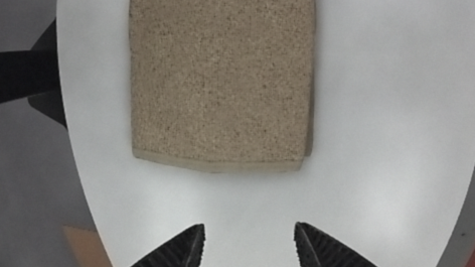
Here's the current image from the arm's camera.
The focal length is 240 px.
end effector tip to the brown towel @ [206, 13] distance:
175 millimetres
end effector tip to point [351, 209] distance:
219 millimetres
